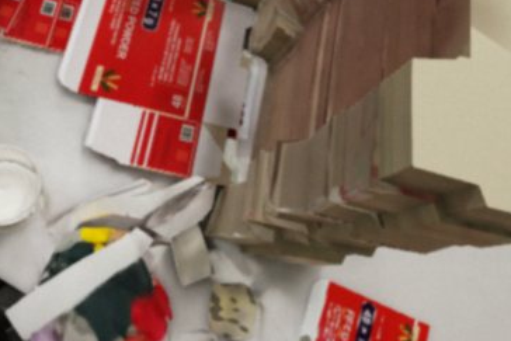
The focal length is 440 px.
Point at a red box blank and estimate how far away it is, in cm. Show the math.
Location: (176, 122)
Endpoints: (70, 56), (244, 94)
Span in the image = √((244 − 70)² + (94 − 56)²) = 178 px
Real span ≈ 25.9 cm
Distance = focal length × real span ÷ span in the image = 440 × 25.9 ÷ 178 = 64.0 cm
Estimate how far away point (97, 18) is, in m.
0.662
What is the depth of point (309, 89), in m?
0.563
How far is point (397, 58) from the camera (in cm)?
40.1
